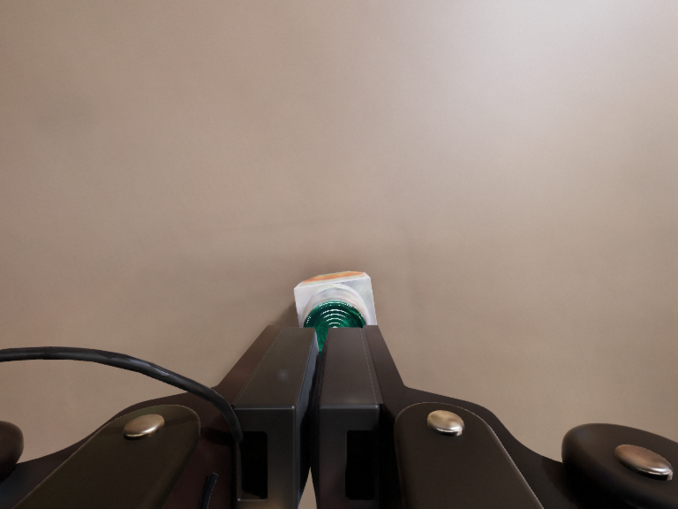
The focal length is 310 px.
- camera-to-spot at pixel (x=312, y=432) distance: 5.4 cm
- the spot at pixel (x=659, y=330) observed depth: 19.7 cm
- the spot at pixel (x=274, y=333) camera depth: 8.9 cm
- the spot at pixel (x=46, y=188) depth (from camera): 19.4 cm
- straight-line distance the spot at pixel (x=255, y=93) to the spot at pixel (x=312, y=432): 19.4 cm
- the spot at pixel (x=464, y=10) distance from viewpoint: 18.9 cm
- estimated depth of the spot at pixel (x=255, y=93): 19.1 cm
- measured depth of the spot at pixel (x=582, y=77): 19.0 cm
